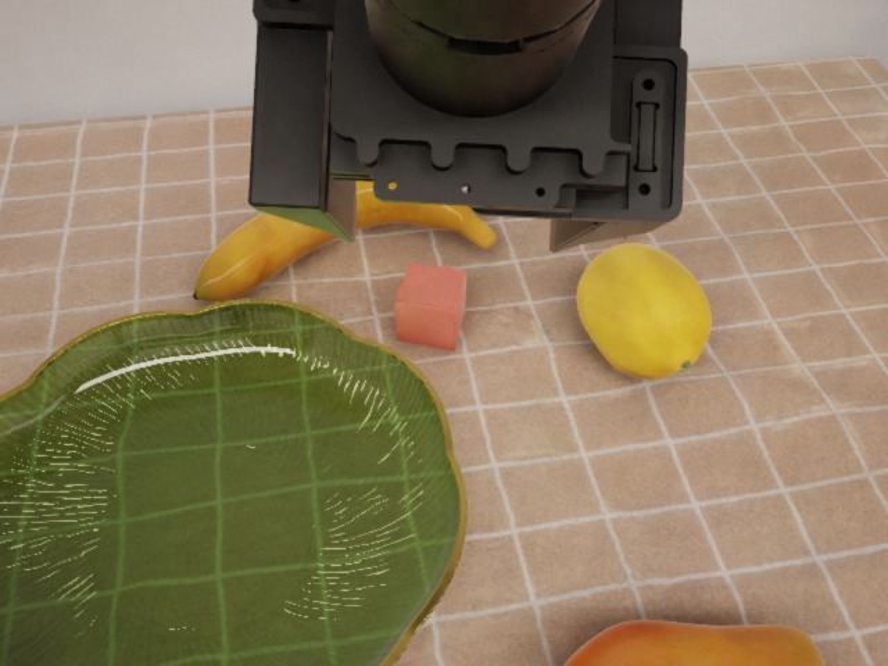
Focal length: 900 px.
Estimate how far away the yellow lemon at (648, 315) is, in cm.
50.4
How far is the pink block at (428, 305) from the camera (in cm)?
52.9
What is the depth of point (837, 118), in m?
0.692
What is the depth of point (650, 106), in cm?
25.6
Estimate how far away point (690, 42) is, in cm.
74.4
